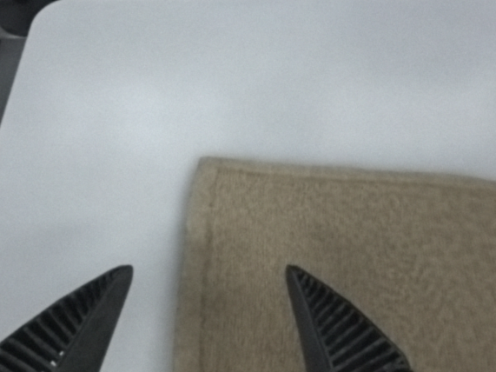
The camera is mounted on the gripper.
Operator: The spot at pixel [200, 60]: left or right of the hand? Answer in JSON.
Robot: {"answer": "left"}
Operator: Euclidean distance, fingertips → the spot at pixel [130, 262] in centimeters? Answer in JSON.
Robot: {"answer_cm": 8.2}
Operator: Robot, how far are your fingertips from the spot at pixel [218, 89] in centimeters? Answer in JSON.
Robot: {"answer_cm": 15.5}
